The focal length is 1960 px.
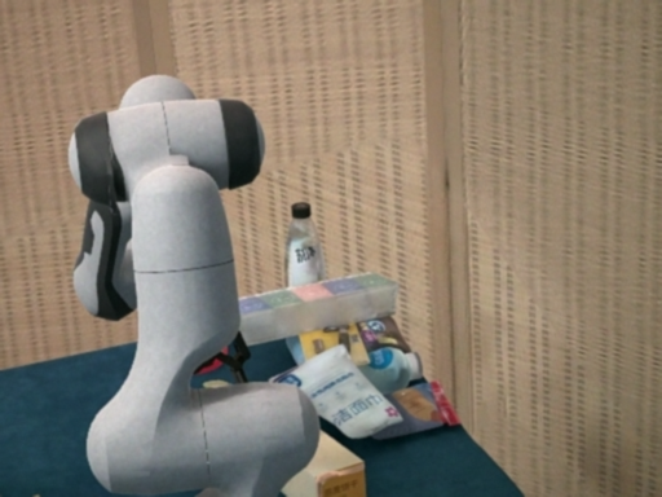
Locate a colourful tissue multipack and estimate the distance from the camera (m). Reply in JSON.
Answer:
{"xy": [338, 298], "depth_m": 2.967}

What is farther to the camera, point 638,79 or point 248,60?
point 248,60

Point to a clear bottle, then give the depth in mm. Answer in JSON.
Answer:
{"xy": [300, 243], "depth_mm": 3025}

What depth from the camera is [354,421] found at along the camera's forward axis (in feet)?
9.01

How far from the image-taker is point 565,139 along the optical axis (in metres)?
3.48

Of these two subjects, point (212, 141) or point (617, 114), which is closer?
point (212, 141)

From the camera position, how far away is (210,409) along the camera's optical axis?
2.13 metres

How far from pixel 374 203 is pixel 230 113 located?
1.57 meters

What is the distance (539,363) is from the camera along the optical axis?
12.227 feet

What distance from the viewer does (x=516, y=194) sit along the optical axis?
11.847 feet

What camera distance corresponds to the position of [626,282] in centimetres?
349.6

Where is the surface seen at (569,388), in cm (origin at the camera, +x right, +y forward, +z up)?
(45.0, 369.5, -26.4)

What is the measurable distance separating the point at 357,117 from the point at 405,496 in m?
1.16

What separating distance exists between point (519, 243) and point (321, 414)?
38.79 inches

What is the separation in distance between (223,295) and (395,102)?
159.1 centimetres

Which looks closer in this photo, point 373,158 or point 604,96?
point 604,96

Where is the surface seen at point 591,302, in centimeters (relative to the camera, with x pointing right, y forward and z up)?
(47.5, 357.4, -9.8)

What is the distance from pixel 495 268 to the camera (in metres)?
3.72

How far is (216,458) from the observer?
2.12m
